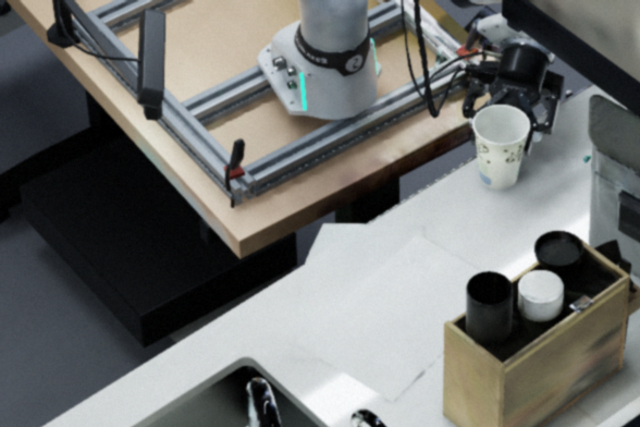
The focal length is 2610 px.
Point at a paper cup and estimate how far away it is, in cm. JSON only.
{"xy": [503, 137], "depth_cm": 411.6}
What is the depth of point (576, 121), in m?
4.217
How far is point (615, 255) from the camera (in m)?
3.751
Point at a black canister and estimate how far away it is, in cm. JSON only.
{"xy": [494, 291], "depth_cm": 363.3}
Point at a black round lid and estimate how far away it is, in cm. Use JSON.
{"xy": [558, 246], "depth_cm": 375.0}
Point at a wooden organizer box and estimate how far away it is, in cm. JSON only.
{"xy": [557, 350], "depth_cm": 367.8}
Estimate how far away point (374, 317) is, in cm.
392.0
